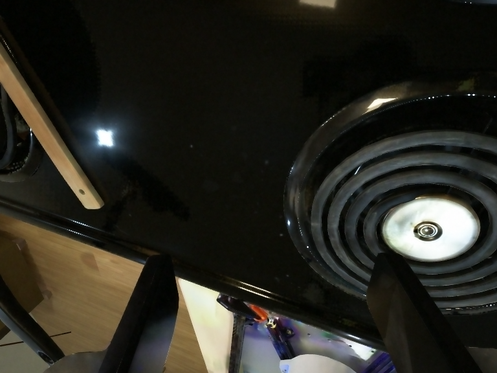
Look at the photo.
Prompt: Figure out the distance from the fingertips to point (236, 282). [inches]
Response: That's about 8.0 inches.

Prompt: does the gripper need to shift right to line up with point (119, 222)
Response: Nope

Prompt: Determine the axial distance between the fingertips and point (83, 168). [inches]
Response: Approx. 7.1 inches.

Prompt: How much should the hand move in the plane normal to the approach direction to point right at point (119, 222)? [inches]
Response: You'd move 5.9 inches left and 4.5 inches down.

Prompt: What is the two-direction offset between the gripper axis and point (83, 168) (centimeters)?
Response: It's 17.2 centimeters left and 5.1 centimeters down.

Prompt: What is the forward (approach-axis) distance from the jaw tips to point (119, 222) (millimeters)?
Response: Around 177 millimeters to go.

